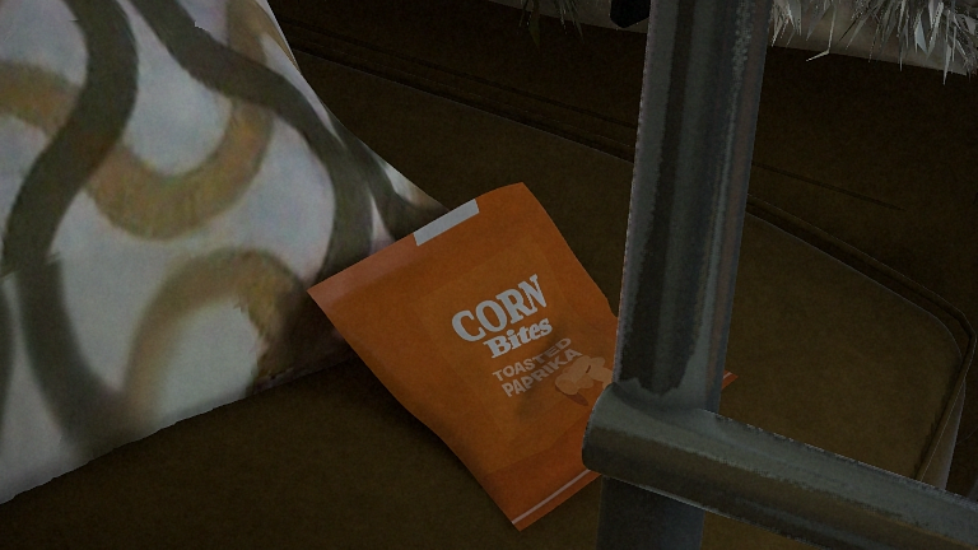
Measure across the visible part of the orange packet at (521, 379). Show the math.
True size ≈ 12.7 cm
Opposite edges: (413, 233), (594, 479)
Size in pixels = √((594 - 413)² + (479 - 233)²) = 305 px
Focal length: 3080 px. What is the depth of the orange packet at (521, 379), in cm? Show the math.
Depth = focal length · true size / size in pixels = 3080 · 12.7 / 305 = 128.2 cm
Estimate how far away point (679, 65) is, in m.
0.614
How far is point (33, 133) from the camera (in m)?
1.161
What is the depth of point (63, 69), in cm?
117.1
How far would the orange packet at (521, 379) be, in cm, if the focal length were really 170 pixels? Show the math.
Depth = focal length · true size / size in pixels = 170 · 12.7 / 305 = 7.1 cm
